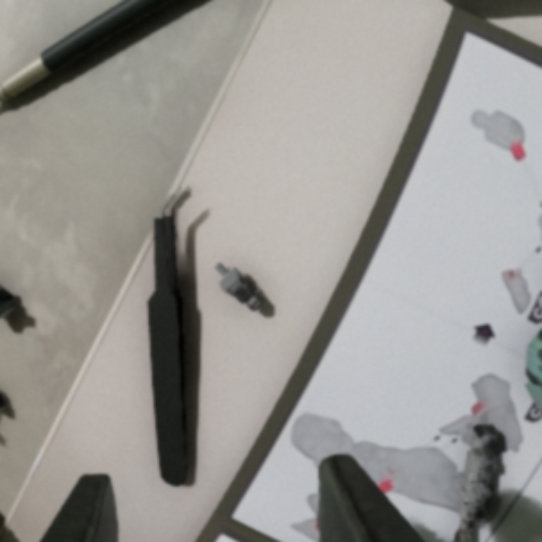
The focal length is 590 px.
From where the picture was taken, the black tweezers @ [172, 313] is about 18 centimetres away.
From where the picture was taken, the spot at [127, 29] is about 18 centimetres away.
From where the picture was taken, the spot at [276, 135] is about 18 centimetres away.
